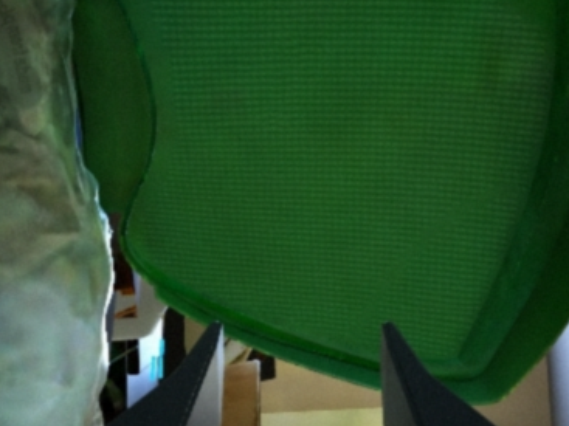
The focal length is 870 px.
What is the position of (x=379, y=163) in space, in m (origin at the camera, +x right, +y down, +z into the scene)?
(0.039, -0.021, 0.361)

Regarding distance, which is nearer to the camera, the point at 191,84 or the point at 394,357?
the point at 394,357

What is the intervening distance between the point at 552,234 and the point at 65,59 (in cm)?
20.6

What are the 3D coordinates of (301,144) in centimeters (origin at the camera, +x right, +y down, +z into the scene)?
(0.7, -2.8, 35.9)

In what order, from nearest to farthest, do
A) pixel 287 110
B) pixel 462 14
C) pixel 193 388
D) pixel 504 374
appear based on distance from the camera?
pixel 193 388
pixel 462 14
pixel 287 110
pixel 504 374

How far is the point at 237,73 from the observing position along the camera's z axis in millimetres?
343

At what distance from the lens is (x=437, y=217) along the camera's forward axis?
36.8cm

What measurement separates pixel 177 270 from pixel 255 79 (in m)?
0.103

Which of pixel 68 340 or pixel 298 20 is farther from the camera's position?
pixel 68 340

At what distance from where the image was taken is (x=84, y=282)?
14.55 inches

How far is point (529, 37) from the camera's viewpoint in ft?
1.061

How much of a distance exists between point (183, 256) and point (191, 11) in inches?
4.54

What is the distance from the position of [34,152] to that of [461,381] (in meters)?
0.212

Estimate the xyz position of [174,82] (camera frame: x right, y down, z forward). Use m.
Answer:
(-0.043, -0.051, 0.345)

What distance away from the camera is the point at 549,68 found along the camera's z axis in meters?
0.327

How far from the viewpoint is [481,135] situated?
1.142ft

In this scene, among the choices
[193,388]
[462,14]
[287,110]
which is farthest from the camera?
[287,110]

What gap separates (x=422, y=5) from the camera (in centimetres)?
32.6

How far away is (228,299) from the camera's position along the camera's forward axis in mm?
401

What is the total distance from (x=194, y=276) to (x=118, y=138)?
0.075 meters

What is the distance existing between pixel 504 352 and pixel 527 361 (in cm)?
1.6

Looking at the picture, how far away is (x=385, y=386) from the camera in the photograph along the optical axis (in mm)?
196

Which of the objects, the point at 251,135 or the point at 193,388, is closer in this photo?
the point at 193,388
